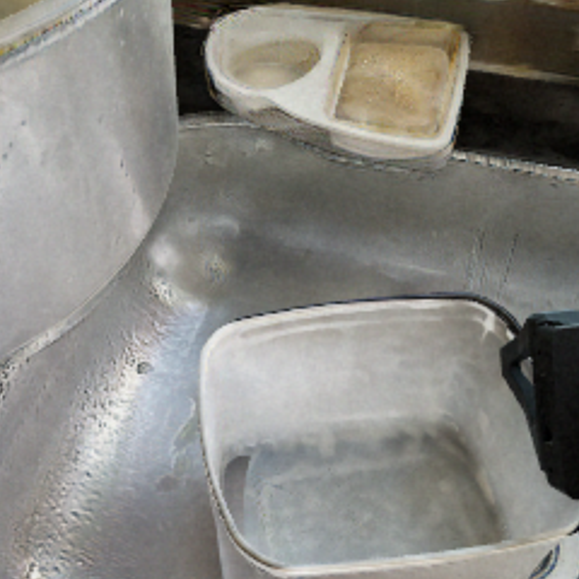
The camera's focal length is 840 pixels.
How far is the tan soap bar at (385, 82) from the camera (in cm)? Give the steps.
Real span ≈ 6.6 cm
Edges: (345, 75), (443, 93)
Apparent span = sqrt((443 - 345)^2 + (93 - 75)^2) = 100 px
Depth = focal length * real span / apparent span = 840 * 6.6 / 100 = 55.4 cm
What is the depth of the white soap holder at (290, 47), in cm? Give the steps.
Real span ≈ 16.9 cm
Edges: (205, 76), (460, 100)
Apparent span = sqrt((460 - 205)^2 + (100 - 76)^2) = 256 px
Depth = focal length * real span / apparent span = 840 * 16.9 / 256 = 55.5 cm
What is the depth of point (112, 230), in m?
0.397
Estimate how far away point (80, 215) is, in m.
0.368
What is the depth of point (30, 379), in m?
0.465
